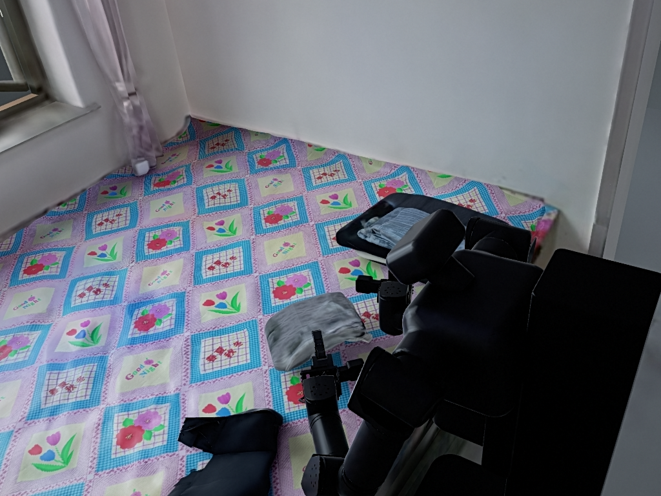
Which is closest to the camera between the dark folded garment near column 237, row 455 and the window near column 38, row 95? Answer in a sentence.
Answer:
Of the dark folded garment near column 237, row 455 and the window near column 38, row 95, nearest the camera position is the dark folded garment.
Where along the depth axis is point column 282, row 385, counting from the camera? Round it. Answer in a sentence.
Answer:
The camera is separated from point column 282, row 385 by 1.8 m.
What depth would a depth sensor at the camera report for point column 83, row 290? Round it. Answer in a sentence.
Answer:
Point column 83, row 290 is at a depth of 2.3 m.
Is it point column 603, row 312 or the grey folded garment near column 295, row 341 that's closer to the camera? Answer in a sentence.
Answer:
Comparing how far point column 603, row 312 and the grey folded garment near column 295, row 341 are from the camera, the nearer is point column 603, row 312.
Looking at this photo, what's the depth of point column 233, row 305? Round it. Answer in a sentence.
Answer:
Point column 233, row 305 appears at a camera distance of 2.1 m.
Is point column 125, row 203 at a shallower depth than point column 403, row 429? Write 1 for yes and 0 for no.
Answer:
0
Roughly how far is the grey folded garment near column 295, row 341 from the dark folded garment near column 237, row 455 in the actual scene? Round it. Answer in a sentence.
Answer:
The grey folded garment near column 295, row 341 and the dark folded garment near column 237, row 455 are 0.4 m apart.
